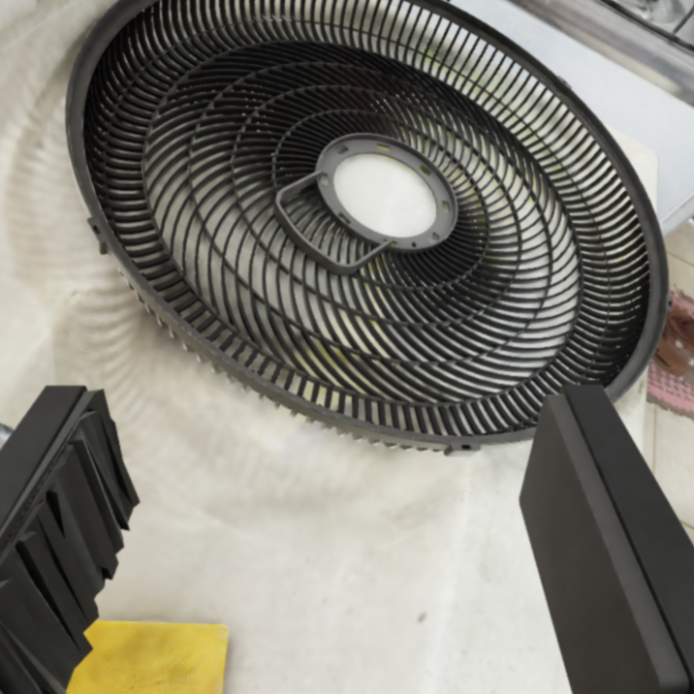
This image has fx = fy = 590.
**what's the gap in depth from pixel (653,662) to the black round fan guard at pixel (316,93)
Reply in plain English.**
That's about 49.1 cm.

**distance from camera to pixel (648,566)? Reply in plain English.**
6.8 cm, roughly.

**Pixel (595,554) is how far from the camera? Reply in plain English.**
Maybe 7.4 cm.

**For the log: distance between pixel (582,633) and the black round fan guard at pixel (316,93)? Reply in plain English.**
roughly 55.1 cm

